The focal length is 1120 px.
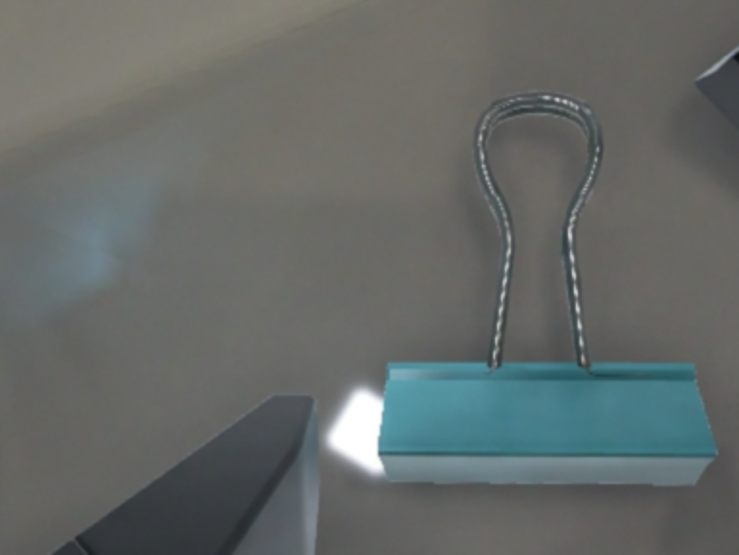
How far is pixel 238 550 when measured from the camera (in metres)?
0.072

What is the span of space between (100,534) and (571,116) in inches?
2.84

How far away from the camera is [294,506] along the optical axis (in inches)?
3.47

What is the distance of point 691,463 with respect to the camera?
10.6 cm

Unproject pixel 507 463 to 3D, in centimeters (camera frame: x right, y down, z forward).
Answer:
(1.4, 1.8, 10.9)

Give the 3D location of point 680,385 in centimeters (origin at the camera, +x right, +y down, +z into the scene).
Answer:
(3.2, 1.1, 11.3)

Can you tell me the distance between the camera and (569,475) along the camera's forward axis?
0.112 m

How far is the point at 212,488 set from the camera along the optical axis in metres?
0.080

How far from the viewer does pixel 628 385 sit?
0.113 m

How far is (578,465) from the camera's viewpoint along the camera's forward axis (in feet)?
0.357

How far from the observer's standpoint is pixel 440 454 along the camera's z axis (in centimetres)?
10.6

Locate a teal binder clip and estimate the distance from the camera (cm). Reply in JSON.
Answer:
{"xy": [486, 427], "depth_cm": 10.8}
